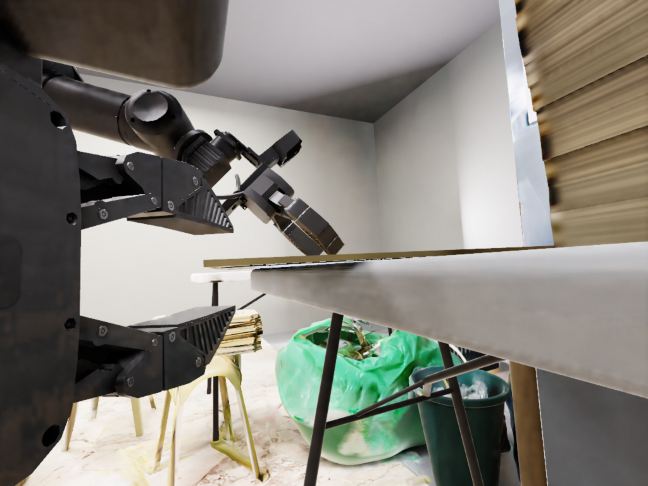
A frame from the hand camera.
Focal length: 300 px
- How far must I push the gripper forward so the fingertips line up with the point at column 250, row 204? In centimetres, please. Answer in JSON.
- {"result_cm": 24.4}
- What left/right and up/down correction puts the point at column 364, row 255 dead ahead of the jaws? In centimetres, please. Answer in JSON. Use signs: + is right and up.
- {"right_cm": 10.1, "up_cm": 1.0}
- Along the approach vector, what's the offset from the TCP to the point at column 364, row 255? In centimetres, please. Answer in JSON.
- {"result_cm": 2.8}
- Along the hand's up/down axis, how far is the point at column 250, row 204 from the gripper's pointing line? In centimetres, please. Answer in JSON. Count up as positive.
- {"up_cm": 9.5}
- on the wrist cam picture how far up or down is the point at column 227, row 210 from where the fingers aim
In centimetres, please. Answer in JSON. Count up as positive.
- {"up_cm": 8.4}
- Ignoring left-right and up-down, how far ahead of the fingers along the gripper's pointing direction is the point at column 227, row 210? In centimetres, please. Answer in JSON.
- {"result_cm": 22.7}
